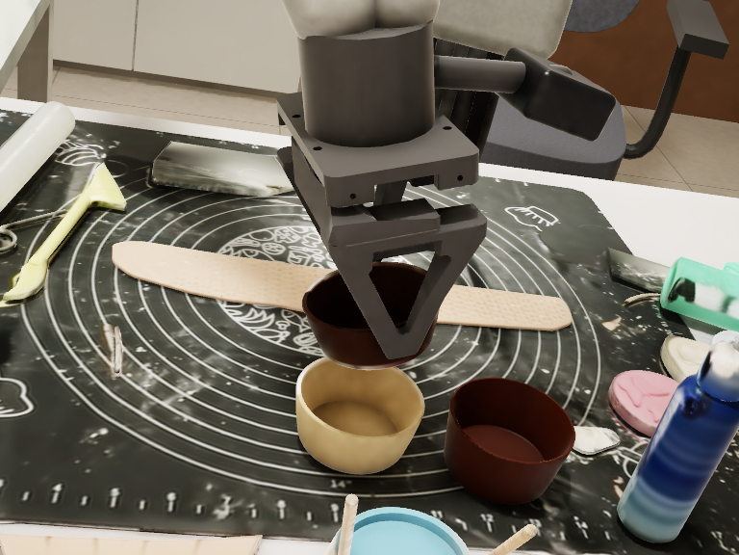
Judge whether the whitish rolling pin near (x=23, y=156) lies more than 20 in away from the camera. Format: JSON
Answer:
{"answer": true}
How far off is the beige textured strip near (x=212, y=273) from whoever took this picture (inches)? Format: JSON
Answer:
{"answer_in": 23.1}
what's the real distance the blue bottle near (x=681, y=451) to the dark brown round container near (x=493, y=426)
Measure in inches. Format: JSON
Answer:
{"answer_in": 4.2}
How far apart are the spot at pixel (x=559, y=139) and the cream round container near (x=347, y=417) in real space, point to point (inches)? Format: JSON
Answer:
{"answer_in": 47.1}
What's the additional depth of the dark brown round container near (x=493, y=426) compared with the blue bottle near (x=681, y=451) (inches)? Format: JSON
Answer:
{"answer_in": 3.0}
